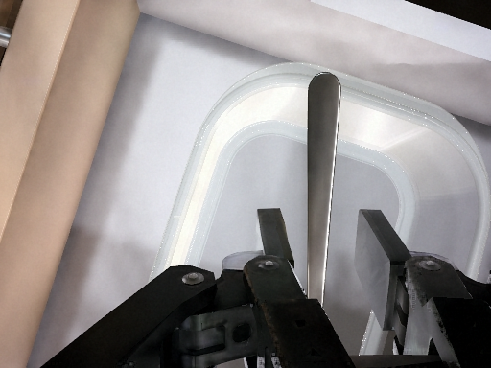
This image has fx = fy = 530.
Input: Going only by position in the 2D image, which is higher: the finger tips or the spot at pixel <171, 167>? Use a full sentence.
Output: The spot at pixel <171, 167> is higher in the 2D image.
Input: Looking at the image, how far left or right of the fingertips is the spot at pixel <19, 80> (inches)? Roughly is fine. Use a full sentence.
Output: Compared with the fingertips, the spot at pixel <19, 80> sits off to the side by 4 in left.
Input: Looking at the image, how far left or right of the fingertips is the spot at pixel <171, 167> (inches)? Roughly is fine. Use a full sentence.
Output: Compared with the fingertips, the spot at pixel <171, 167> sits off to the side by 2 in left.
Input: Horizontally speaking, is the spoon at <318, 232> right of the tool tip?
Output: yes
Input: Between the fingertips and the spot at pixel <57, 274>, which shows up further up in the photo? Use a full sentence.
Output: The fingertips are further up in the photo.
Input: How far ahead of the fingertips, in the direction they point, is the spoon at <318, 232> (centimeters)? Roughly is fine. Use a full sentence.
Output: The spoon at <318, 232> lies ahead of the gripper tips, along the gripper axis, by 5 cm.
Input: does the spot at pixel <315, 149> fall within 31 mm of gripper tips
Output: no
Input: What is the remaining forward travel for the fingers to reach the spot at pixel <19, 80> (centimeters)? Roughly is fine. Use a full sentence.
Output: Projected onto the approach axis, the distance from the fingertips to the spot at pixel <19, 80> comes to 2 cm.
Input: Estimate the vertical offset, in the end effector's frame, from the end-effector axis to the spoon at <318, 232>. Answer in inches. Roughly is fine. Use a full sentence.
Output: The TCP, moving up or down in the gripper's own frame to center on the spoon at <318, 232>, needs to go 1 in down.
